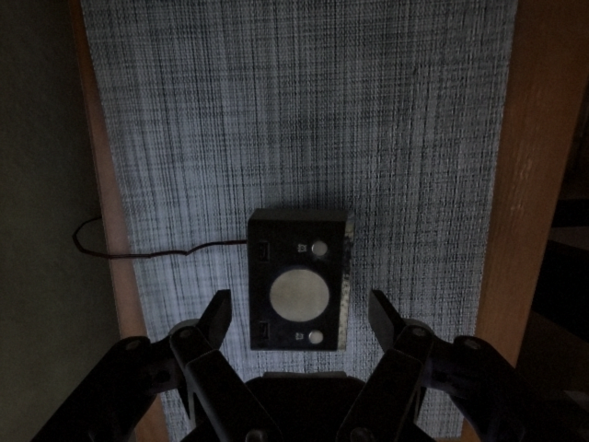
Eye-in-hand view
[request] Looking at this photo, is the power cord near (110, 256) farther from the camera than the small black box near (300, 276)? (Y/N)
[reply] Y
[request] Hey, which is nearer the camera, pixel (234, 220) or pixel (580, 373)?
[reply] pixel (234, 220)
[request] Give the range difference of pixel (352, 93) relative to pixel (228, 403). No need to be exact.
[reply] about 5 inches
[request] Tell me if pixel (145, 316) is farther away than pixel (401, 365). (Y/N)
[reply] Y
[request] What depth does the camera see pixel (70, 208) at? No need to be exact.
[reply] about 11 inches
